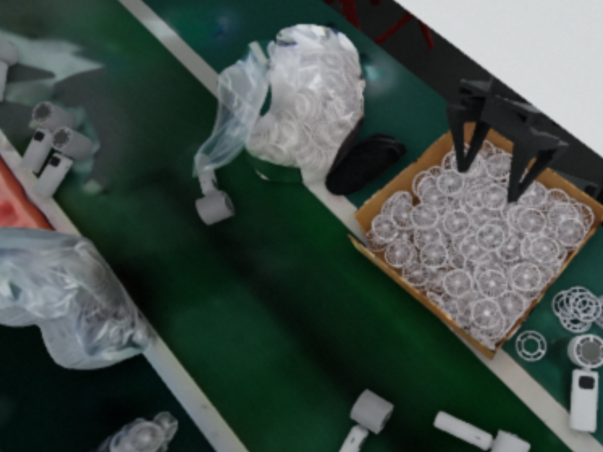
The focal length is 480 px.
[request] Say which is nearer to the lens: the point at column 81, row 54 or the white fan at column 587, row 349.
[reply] Closer: the white fan at column 587, row 349
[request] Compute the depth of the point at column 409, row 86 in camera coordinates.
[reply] The depth is 1040 millimetres.
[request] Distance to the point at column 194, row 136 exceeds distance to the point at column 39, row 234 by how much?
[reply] Close to 241 millimetres.
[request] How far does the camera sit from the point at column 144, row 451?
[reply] Roughly 932 millimetres from the viewpoint.
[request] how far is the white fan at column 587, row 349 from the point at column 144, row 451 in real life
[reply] Roughly 793 millimetres.
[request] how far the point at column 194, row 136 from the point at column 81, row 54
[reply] Around 410 millimetres.
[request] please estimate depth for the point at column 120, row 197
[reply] Looks like 1174 millimetres.
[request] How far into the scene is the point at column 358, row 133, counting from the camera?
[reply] It's about 1030 millimetres away.
